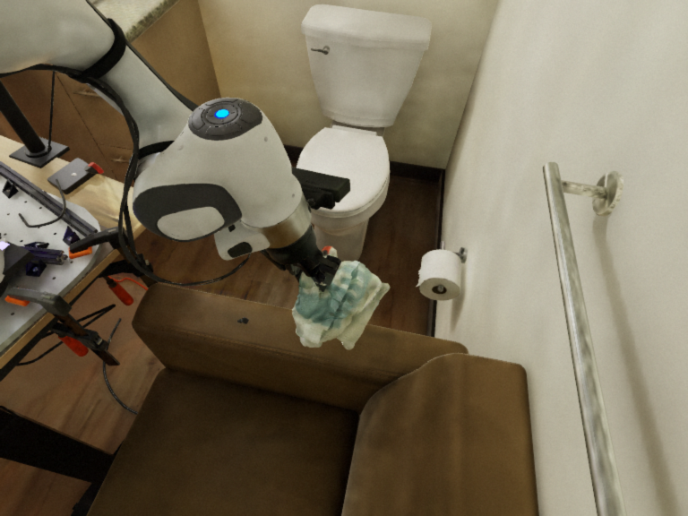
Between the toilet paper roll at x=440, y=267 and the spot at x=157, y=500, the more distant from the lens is the toilet paper roll at x=440, y=267.
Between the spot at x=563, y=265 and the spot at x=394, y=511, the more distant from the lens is the spot at x=394, y=511.
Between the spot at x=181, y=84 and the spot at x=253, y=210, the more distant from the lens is the spot at x=181, y=84.
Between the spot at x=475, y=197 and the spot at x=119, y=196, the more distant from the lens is the spot at x=475, y=197.
